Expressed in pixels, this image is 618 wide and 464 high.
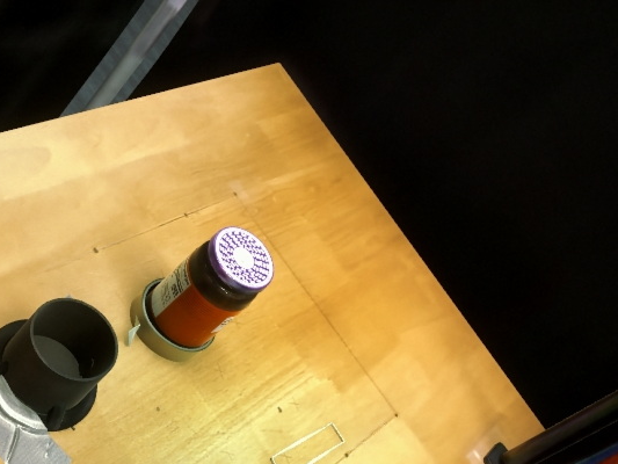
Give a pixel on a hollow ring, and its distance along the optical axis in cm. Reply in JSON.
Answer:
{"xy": [153, 336], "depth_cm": 98.1}

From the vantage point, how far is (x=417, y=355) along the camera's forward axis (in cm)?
123.9

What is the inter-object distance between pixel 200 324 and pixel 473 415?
42.7cm

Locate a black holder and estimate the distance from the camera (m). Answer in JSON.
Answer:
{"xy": [44, 368], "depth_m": 0.835}

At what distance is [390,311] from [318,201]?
16.0 cm

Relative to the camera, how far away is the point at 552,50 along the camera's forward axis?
1.263 metres

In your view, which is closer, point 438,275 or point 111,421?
point 111,421

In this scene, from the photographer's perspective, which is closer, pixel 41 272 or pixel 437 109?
pixel 41 272

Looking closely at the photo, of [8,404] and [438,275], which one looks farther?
[438,275]

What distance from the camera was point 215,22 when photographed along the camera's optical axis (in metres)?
1.424

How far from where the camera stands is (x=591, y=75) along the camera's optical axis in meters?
1.252

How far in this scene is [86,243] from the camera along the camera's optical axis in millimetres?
1017

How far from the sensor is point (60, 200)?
3.368ft

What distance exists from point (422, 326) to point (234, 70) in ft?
1.437

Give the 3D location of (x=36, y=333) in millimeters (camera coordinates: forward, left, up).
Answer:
(915, 238, -89)

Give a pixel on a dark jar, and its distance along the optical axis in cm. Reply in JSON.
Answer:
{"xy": [202, 301], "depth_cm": 94.2}

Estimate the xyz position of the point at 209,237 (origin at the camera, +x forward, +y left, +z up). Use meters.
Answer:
(1.129, 0.107, -0.006)

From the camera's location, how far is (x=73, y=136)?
1.085 m

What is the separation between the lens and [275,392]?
1065mm

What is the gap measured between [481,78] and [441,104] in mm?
65

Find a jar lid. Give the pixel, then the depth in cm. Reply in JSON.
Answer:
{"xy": [242, 268], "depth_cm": 93.8}
